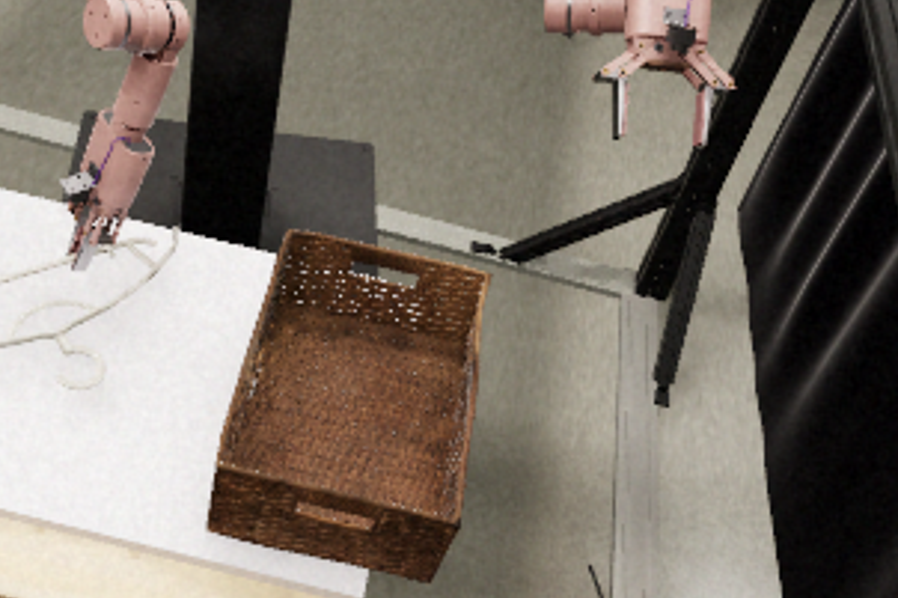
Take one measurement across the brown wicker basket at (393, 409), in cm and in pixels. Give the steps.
Physical span ≈ 26.4 cm
Edge pixels: (237, 377), (472, 430)
Span in pixels = √((472 − 237)² + (430 − 377)²) = 241 px
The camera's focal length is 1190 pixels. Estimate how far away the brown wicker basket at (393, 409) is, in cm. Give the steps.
Distance from the camera = focal length × physical span ÷ span in pixels = 1190 × 26.4 ÷ 241 = 130.4 cm
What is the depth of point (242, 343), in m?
1.500
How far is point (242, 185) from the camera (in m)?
1.973
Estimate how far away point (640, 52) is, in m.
1.255
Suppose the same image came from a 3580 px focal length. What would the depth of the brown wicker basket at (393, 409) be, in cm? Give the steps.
Distance from the camera = focal length × physical span ÷ span in pixels = 3580 × 26.4 ÷ 241 = 392.2 cm
